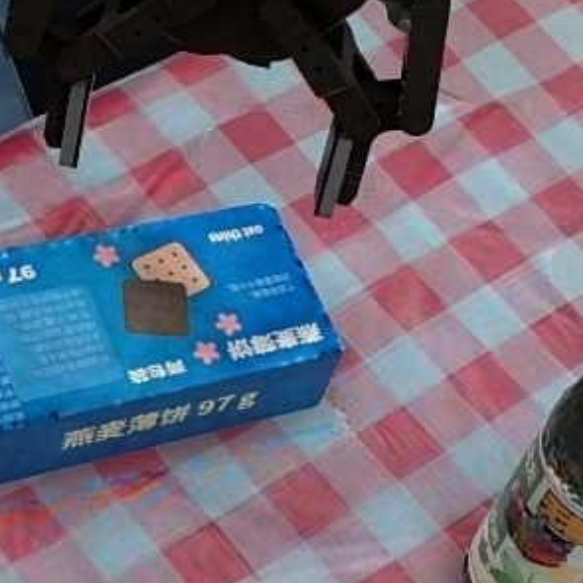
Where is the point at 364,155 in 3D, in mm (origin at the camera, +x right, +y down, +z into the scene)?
(25, -48, 750)

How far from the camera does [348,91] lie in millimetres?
727

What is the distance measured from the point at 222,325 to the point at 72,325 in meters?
0.07

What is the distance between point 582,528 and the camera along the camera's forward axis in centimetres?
89.1

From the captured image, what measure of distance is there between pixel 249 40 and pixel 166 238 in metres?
0.30

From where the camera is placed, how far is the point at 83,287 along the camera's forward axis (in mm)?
983

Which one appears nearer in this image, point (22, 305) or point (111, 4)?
point (111, 4)

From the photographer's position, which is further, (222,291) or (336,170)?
(222,291)

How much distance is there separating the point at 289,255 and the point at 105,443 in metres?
0.13

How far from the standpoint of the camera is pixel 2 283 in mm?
973

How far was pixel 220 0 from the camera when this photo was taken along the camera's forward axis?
708mm

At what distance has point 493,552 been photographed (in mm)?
945

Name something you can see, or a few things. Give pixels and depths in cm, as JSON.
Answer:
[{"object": "blue cookie box", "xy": [178, 364], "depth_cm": 97.0}, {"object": "dark brown bottle", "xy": [558, 512], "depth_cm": 89.3}]

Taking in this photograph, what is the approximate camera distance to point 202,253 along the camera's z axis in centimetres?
101.1

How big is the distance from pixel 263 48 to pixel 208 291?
11.54 inches

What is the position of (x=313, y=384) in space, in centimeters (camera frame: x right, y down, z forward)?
(1.0, 4.4, 101.2)

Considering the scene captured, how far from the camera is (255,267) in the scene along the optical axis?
3.327 feet
